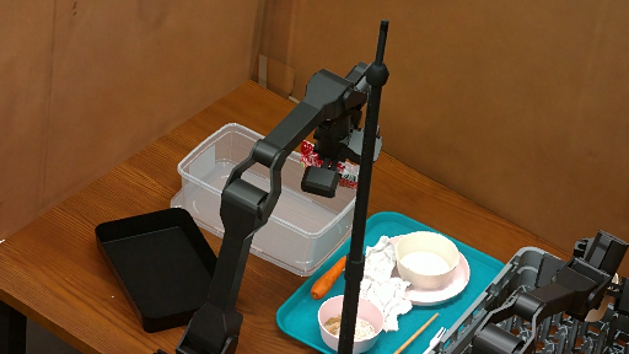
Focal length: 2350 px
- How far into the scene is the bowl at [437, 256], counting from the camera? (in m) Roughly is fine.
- 4.4m
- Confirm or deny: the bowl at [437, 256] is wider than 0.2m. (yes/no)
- No
